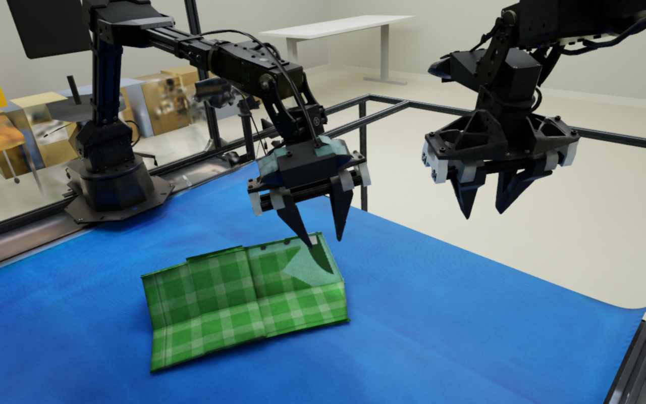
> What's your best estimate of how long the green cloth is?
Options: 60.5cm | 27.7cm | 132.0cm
27.7cm
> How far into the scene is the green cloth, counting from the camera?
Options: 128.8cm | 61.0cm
61.0cm
